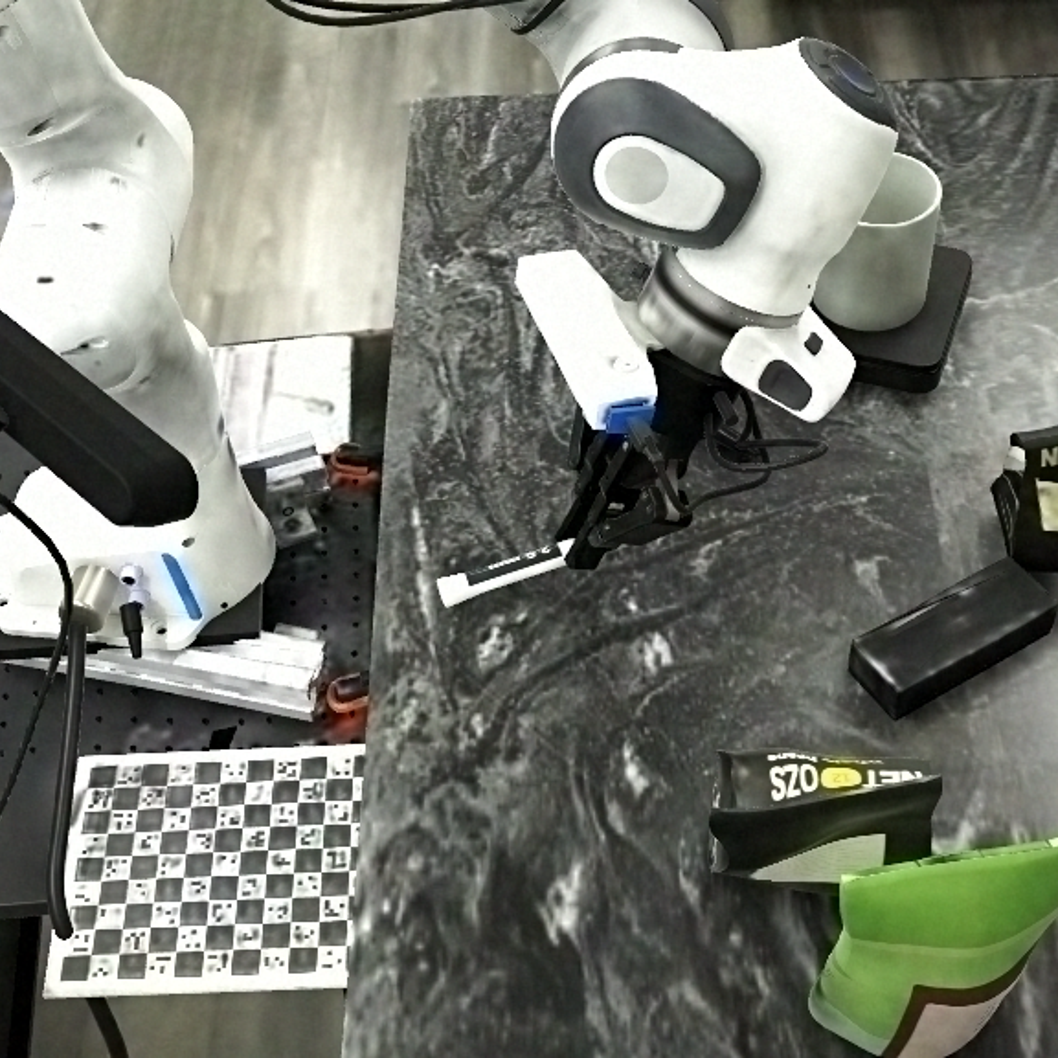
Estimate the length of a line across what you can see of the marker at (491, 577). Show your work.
Physical size ~ 8.3 cm
Edges: (440, 593), (565, 555)
Apparent size = sqrt((565 - 440)**2 + (593 - 555)**2) = 131 px
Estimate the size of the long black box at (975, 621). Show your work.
Physical size ~ 12.9 cm
Edges: (862, 686), (1041, 585)
Apparent size = sqrt((1041 - 862)**2 + (686 - 585)**2) = 206 px
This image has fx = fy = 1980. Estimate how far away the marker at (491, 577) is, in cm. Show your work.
Distance = focal length * physical size / apparent size = 1980 * 8.3 / 131 = 125.5 cm
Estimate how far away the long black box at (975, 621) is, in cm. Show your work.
Distance = focal length * physical size / apparent size = 1980 * 12.9 / 206 = 124.0 cm
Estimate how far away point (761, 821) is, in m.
0.951
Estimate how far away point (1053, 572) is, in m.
1.256
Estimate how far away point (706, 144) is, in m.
1.036
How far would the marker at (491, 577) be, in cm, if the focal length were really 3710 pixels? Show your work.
Distance = focal length * physical size / apparent size = 3710 * 8.3 / 131 = 235.1 cm
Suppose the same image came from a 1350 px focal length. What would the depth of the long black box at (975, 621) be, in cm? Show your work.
Distance = focal length * physical size / apparent size = 1350 * 12.9 / 206 = 84.5 cm
